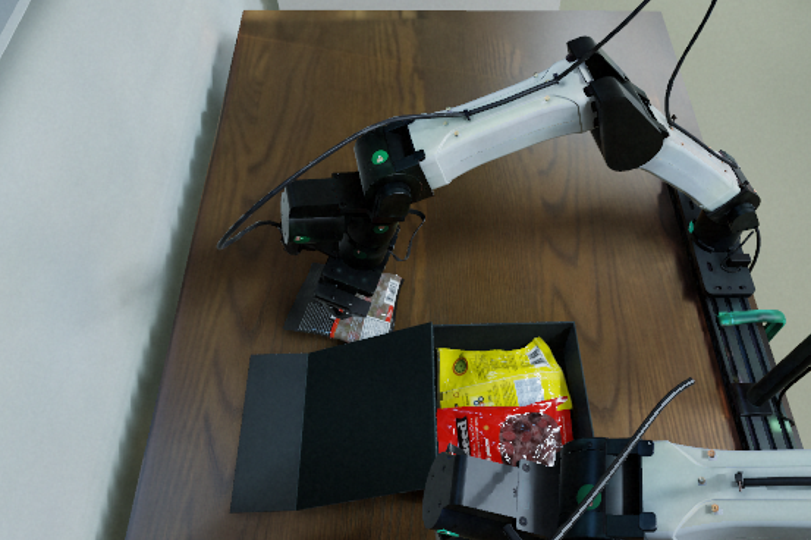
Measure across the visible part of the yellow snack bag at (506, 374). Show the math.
Actual size ≈ 16.0 cm
Opposite edges: (437, 376), (563, 373)
Apparent size = √((563 − 437)² + (376 − 373)²) = 126 px
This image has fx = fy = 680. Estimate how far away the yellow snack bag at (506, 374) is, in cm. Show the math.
Distance from the camera = focal length × actual size / apparent size = 680 × 16.0 / 126 = 86.3 cm
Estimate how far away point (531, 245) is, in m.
1.020
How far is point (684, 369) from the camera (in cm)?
91.0
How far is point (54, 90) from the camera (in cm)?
76.1
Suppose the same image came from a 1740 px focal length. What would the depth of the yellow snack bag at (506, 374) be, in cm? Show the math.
Distance from the camera = focal length × actual size / apparent size = 1740 × 16.0 / 126 = 221.0 cm
